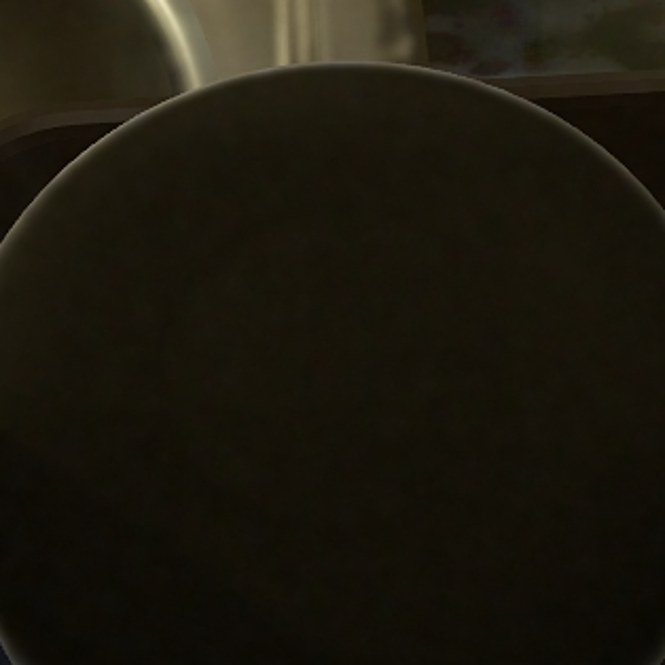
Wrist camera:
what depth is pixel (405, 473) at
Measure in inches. 2.9 in
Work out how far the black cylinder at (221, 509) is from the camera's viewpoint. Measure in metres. 0.075 m
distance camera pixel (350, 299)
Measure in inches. 3.2 in
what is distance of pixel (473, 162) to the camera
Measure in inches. 3.3 in
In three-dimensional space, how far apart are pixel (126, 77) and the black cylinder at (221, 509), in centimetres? 35.3 cm
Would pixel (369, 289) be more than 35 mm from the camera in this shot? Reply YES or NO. YES
